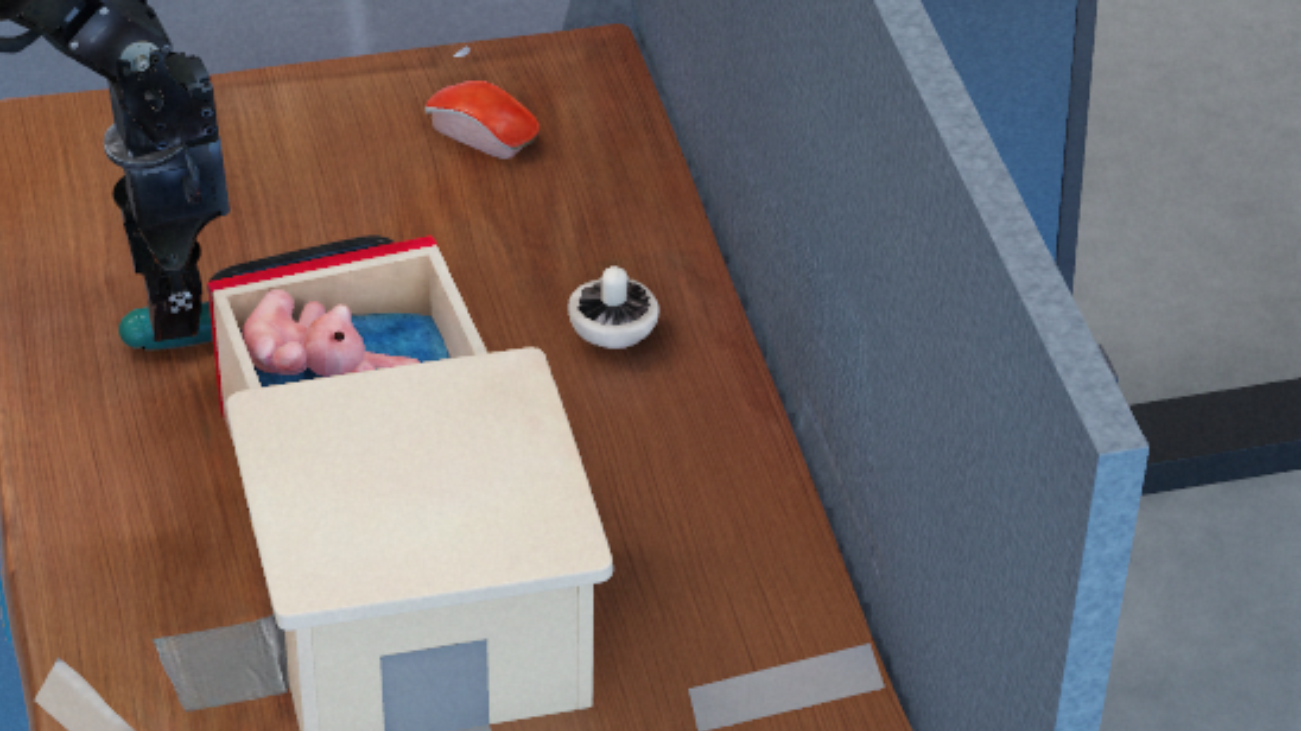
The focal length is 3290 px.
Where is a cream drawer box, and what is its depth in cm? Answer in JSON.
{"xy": [480, 490], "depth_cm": 147.9}
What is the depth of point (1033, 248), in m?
1.29
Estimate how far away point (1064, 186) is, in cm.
219.4
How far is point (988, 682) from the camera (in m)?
1.40
